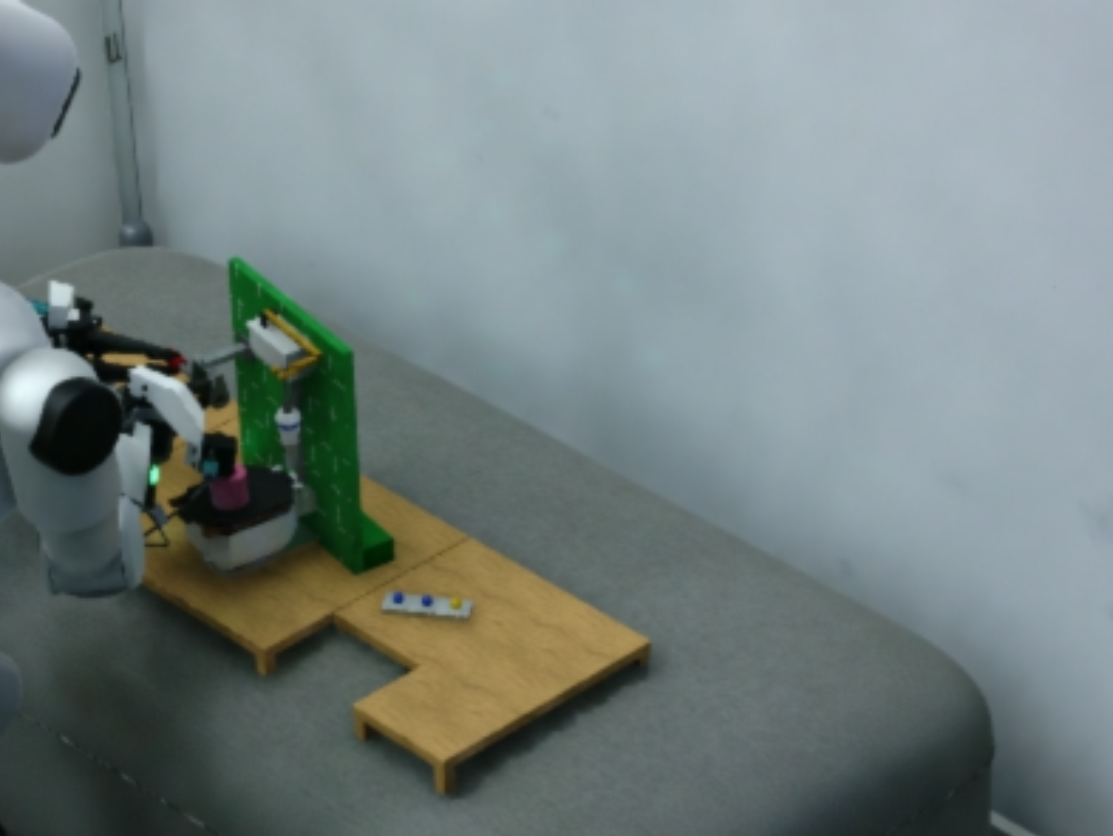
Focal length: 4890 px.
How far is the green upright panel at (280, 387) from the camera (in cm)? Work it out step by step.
Actual span ~ 24.6 cm
Endpoints: (278, 289), (285, 557)
Apparent span = sqrt((285 - 278)**2 + (557 - 289)**2) = 268 px
Distance from the camera = focal length * actual span / apparent span = 4890 * 24.6 / 268 = 448.9 cm
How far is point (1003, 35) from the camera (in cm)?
406.9
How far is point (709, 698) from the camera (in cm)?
421.1
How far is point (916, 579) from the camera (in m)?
4.464
